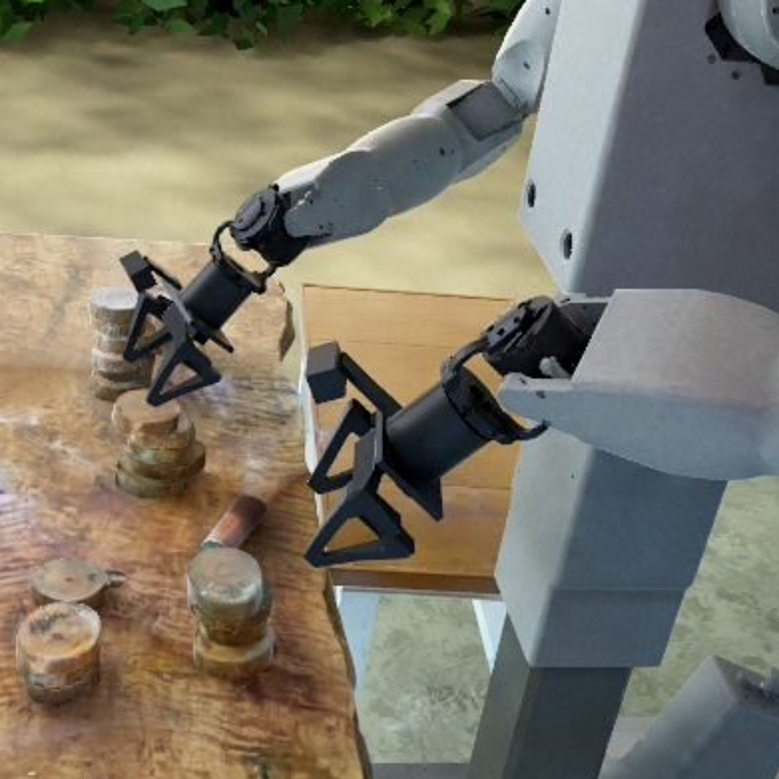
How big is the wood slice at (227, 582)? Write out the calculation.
Physical size ≈ 6.9 cm
Edges: (187, 582), (260, 582)
Size in the image = 260 - 187 = 73 px
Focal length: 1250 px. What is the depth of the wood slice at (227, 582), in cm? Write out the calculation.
Depth = focal length · physical size / size in the image = 1250 · 6.9 / 73 = 118.2 cm
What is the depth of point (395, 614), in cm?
258.0
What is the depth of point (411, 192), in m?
1.44
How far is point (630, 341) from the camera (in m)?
0.80
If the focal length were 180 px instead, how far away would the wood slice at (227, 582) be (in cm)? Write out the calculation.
Depth = focal length · physical size / size in the image = 180 · 6.9 / 73 = 17.0 cm
